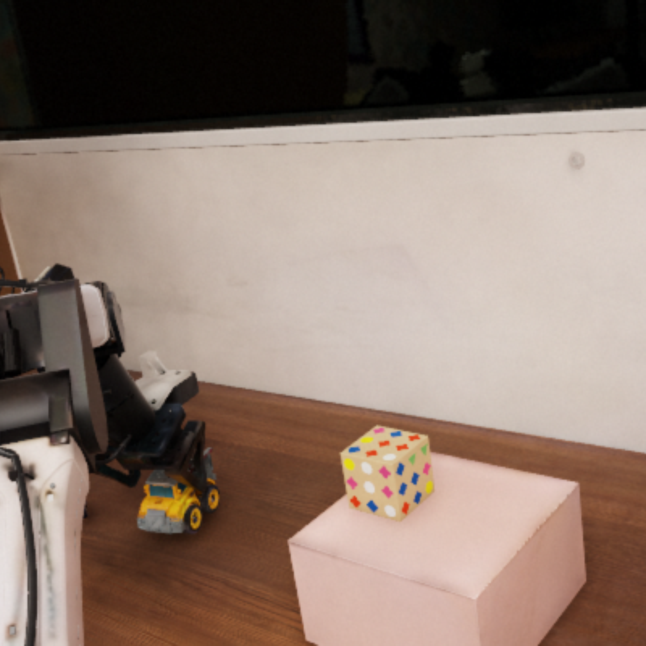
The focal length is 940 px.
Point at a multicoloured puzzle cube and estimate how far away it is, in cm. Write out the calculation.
Pixel: (375, 482)
Edge pixels: (382, 426), (393, 519)
Span in pixels = √((393 - 382)² + (519 - 426)²) = 94 px
Physical span ≈ 8.5 cm
Distance from the camera = focal length × physical span / span in pixels = 940 × 8.5 / 94 = 85.0 cm
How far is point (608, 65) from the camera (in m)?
0.98
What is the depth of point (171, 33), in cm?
129.6
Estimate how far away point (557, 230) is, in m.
1.01
